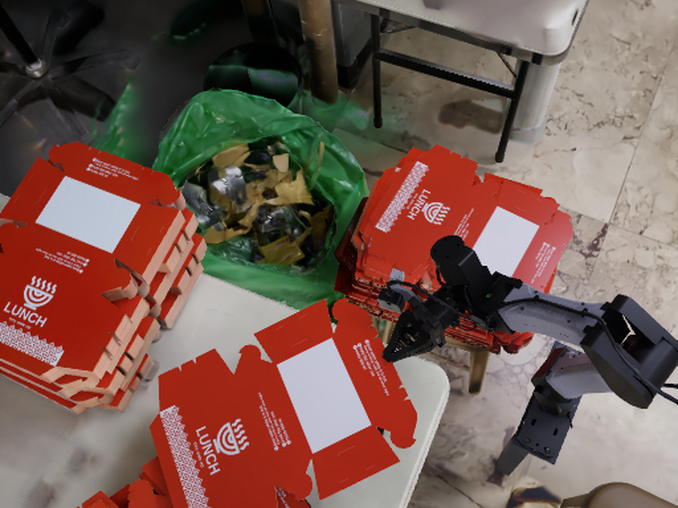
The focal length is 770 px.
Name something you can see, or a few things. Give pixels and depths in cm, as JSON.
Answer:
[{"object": "brown cylinder", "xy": [326, 85], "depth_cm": 244.2}, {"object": "flattened box", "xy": [240, 418], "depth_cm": 125.9}]

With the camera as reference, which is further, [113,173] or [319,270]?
[319,270]

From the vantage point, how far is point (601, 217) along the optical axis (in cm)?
232.9

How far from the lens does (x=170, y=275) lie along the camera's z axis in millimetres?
1431

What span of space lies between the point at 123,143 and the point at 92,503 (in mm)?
1523

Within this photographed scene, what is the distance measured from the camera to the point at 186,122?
209.0 centimetres

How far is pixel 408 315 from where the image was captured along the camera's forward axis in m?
1.250

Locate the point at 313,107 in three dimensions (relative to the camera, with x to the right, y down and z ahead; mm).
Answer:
(-85, -482, 2551)

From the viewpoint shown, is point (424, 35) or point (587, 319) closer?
point (587, 319)

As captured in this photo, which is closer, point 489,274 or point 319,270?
point 489,274

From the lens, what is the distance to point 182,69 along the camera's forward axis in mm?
2646

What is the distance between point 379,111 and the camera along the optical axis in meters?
2.422

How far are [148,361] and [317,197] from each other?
2.768 ft

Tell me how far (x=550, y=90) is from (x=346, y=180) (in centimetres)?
70.2

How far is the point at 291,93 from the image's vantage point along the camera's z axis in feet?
8.162

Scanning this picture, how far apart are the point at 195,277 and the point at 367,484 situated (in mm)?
518

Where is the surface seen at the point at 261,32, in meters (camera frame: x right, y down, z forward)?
(-0.252, -0.720, 2.515)

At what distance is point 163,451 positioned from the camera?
1.263 metres
